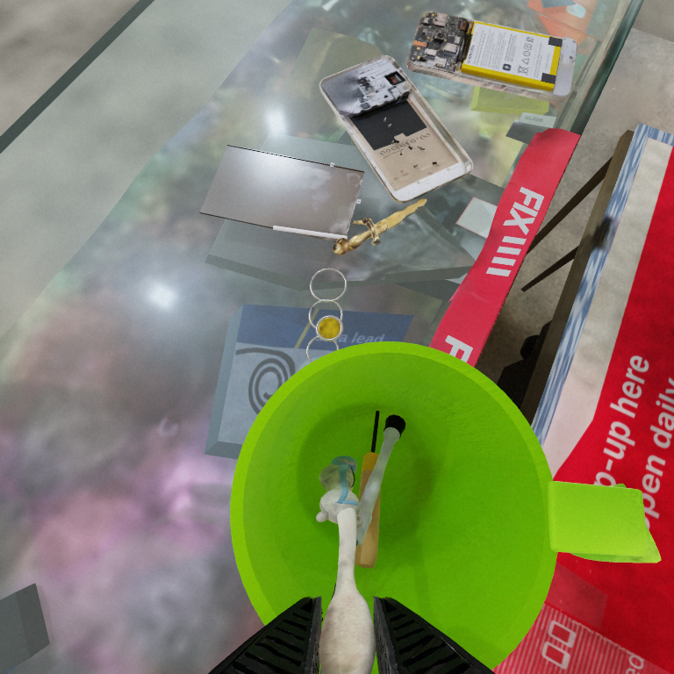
The phone back cover at <389, 166> and the point at <395, 648>: which is further from the camera? Use a full sentence. Given the phone back cover at <389, 166> and the point at <395, 648>, the farther one from the lens is the phone back cover at <389, 166>.
Of the two, the point at <556, 54> and the toothbrush at <349, 624>, which one is farther back? Use a full sentence. Between the point at <556, 54> and the toothbrush at <349, 624>, the one lying at greater depth is the point at <556, 54>.
I'd like to know the distance between the silver linked rings at <325, 327> and the toothbrush at <349, 624>. Use a full sentence. The vector from the silver linked rings at <325, 327> to the toothbrush at <349, 624> has a length of 20.0 cm.
